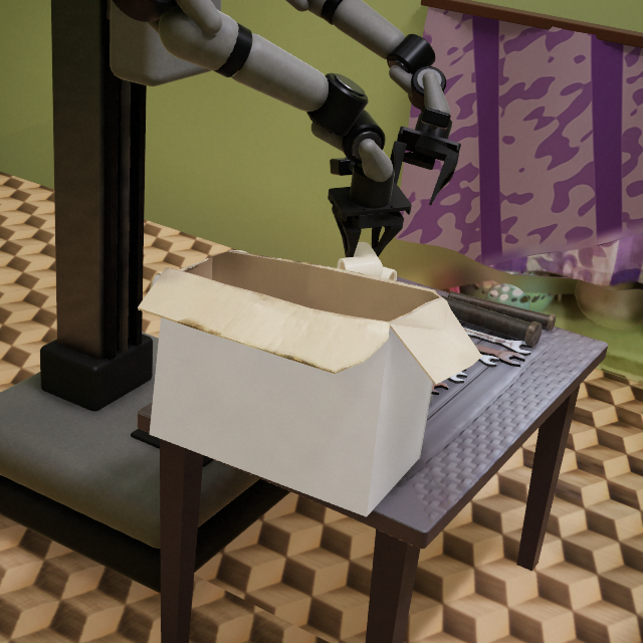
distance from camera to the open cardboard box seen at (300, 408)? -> 1.35 meters
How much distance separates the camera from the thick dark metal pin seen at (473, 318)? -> 1.81 meters
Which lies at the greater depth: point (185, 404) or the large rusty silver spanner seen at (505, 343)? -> the large rusty silver spanner seen at (505, 343)
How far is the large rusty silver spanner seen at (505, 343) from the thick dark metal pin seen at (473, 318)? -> 0.07 meters
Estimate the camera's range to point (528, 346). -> 1.77 meters
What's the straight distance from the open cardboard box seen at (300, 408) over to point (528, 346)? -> 0.55 meters
